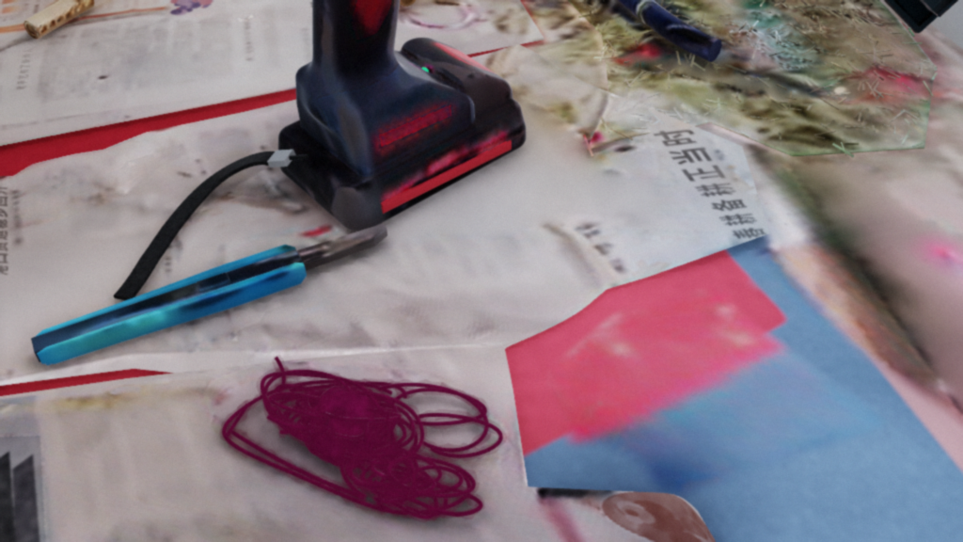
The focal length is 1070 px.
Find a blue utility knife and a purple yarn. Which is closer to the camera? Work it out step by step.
Blue utility knife: at (102, 324), depth ≈ 49.7 cm
Purple yarn: at (345, 429), depth ≈ 44.2 cm
Depths: 44.2 < 49.7
Answer: purple yarn
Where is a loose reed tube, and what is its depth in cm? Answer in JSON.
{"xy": [55, 14], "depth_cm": 70.4}
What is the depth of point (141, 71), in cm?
67.0
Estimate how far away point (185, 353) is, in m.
0.497
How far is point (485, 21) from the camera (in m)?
0.695
